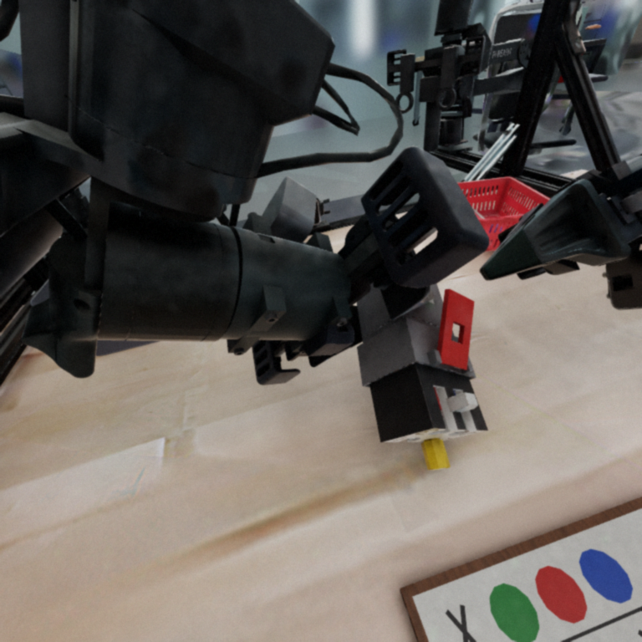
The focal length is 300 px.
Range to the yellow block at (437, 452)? 18.8cm
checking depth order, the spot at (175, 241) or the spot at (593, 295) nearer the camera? the spot at (175, 241)
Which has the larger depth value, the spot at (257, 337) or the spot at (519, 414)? the spot at (519, 414)
